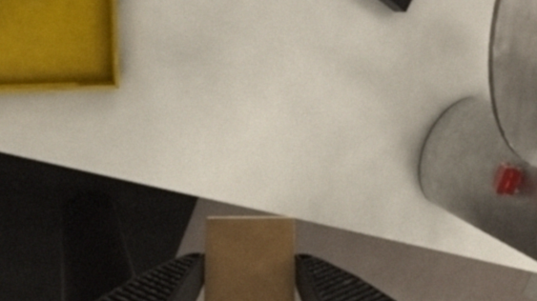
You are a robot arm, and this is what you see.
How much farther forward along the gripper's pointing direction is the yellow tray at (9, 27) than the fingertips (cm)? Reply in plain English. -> The forward offset of the yellow tray at (9, 27) from the gripper's fingertips along the gripper's axis is 13.5 centimetres.
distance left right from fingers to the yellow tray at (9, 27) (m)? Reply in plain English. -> Measured sideways from the fingers, the position of the yellow tray at (9, 27) is 0.169 metres left.
